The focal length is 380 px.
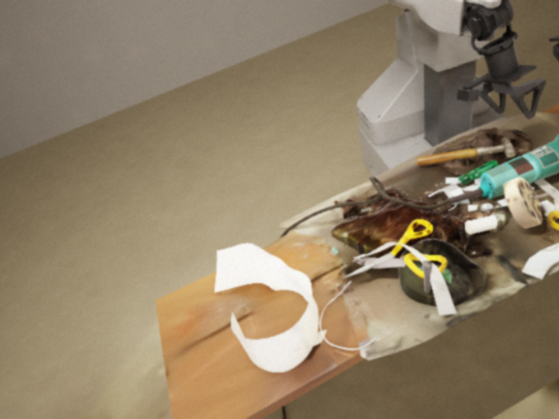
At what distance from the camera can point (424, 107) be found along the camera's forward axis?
1.325m

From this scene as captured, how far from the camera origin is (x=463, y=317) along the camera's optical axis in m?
0.633

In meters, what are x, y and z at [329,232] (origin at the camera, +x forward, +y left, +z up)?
(0.903, -0.124, -0.055)

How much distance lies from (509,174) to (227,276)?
2.159 ft

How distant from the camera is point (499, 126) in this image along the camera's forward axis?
40.09 inches

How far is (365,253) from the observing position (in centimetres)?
81.2

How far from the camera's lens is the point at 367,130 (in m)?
1.486

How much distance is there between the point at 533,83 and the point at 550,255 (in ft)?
1.117

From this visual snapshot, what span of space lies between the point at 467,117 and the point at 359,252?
750mm

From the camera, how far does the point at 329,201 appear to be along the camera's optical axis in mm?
1017

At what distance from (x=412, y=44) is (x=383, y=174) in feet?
1.888

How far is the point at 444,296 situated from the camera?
650mm

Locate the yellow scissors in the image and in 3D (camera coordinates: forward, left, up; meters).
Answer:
(558,207), at (0.768, -0.594, 0.005)

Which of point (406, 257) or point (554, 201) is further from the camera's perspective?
point (554, 201)

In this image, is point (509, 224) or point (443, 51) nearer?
point (509, 224)

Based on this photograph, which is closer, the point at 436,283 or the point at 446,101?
the point at 436,283

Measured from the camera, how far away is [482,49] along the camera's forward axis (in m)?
0.749

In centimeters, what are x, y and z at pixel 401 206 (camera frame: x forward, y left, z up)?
(83.5, -27.8, 0.7)

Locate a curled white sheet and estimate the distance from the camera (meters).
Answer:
(276, 351), 0.653 meters
